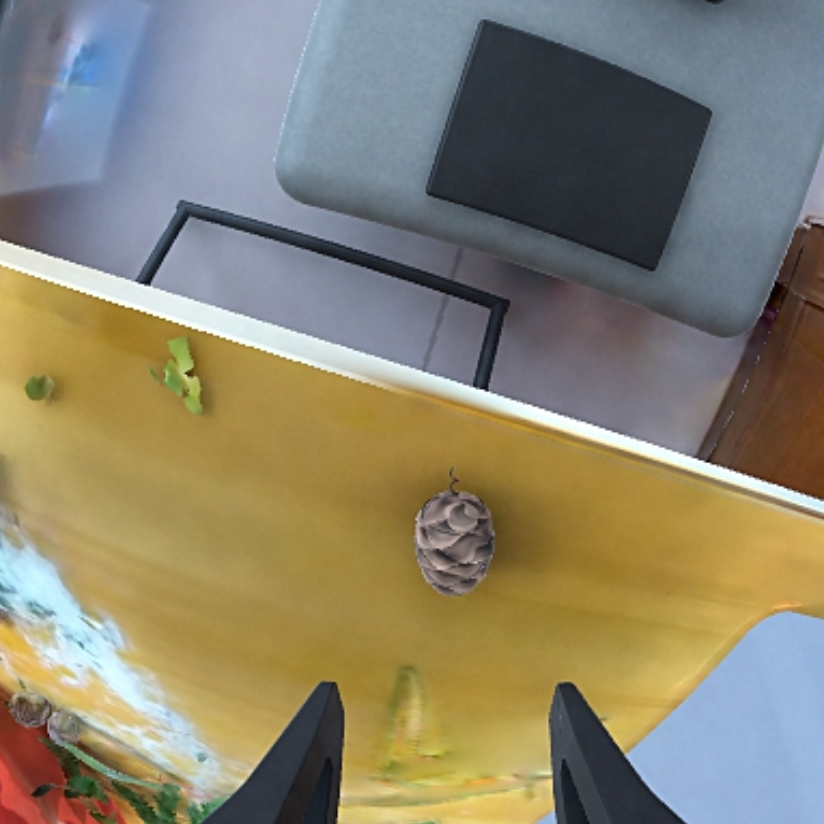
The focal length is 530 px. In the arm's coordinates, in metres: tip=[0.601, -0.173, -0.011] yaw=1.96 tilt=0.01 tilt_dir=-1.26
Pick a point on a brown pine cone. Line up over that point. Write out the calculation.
Brown pine cone: at (457, 545)
Spot straight below the gripper: (449, 574)
Offset right in the picture ≈ 0.002 m
Offset up in the picture ≈ 0.009 m
Picture right, in the arm's axes = (cos(yaw), sin(yaw)) = (cos(1.96), sin(1.96)) = (-0.379, 0.925)
Picture up, in the arm's axes = (-sin(yaw), cos(yaw)) = (-0.925, -0.379)
Move = offset right × picture right + offset up × picture up = 0.002 × (-0.379, 0.925) + 0.009 × (-0.925, -0.379) = (-0.009, -0.002) m
Goal = tip + move = (0.601, -0.173) + (-0.009, -0.002) = (0.592, -0.175) m
Length of the move = √((-0.009)² + (-0.002)²) = 0.009 m
Already lined up (within 0.02 m)? 0.009 < 0.02, so yes
